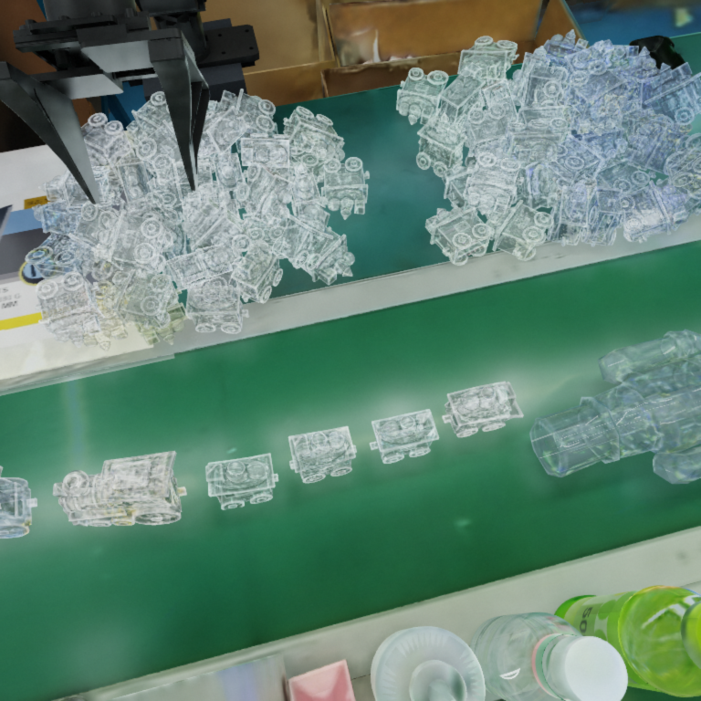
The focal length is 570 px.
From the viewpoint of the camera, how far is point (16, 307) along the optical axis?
0.637 m

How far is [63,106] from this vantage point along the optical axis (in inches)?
16.29

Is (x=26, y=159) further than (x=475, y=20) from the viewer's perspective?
No

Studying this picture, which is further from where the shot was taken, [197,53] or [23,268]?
[197,53]

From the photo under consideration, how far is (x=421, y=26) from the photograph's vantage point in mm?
1474

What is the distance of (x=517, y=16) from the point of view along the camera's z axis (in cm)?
149.9

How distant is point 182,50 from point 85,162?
13.8cm

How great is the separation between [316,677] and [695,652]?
0.884 feet

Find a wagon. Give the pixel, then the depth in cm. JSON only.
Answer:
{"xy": [444, 148], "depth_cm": 67.9}

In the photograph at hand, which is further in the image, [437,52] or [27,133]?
[437,52]

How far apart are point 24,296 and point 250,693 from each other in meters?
0.518

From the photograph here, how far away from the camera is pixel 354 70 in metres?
1.128

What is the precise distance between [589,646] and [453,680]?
3.07 inches

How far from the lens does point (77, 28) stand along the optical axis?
344 millimetres

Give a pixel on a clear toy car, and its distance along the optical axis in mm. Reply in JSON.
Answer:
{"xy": [594, 88], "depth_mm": 656}

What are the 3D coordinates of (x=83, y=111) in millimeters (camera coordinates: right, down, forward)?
(-544, -486, 1165)

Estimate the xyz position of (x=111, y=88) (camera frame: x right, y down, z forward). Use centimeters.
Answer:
(-17.8, -19.5, 42.6)

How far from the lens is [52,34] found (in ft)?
1.129

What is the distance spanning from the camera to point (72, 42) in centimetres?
34.7
